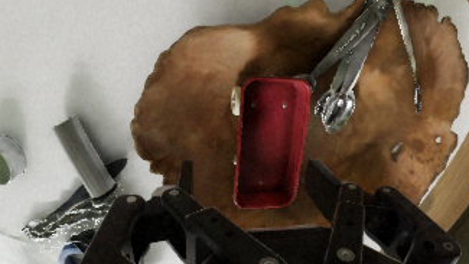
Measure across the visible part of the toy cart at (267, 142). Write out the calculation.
True size ≈ 5.0 cm
Opposite edges: (238, 142), (305, 142)
Size in pixels = 305 − 238 = 67 px
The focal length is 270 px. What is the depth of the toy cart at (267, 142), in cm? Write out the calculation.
Distance from the camera = focal length × true size ÷ size in pixels = 270 × 5.0 ÷ 67 = 20.1 cm
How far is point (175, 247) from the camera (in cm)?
11.2
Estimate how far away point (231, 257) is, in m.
0.073
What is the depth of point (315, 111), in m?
0.221
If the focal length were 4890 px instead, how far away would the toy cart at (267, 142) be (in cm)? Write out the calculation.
Distance from the camera = focal length × true size ÷ size in pixels = 4890 × 5.0 ÷ 67 = 364.9 cm
